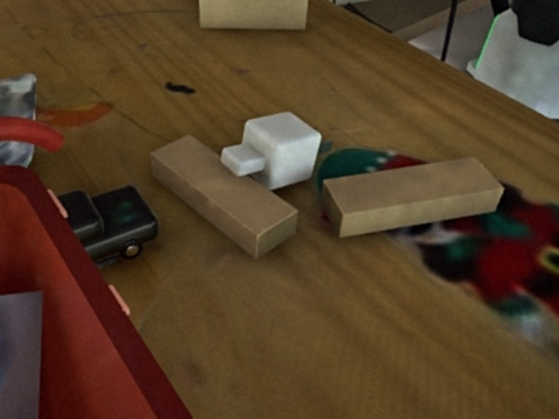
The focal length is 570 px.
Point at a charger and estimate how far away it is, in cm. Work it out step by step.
Position in the image: (290, 149)
Edges: (244, 127), (309, 177)
Size in pixels = sqrt((309 - 244)^2 + (177 - 127)^2) = 82 px
Actual size ≈ 4.0 cm
Distance = focal length * actual size / size in pixels = 570 * 4.0 / 82 = 27.8 cm
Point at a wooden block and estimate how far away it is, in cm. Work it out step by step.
Position in the image: (415, 205)
Edges: (323, 209), (499, 182)
Size in pixels = sqrt((499 - 323)^2 + (209 - 182)^2) = 178 px
Actual size ≈ 7.8 cm
Distance = focal length * actual size / size in pixels = 570 * 7.8 / 178 = 25.0 cm
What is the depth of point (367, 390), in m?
0.19
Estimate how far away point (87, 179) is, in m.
0.28
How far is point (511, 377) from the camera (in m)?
0.20
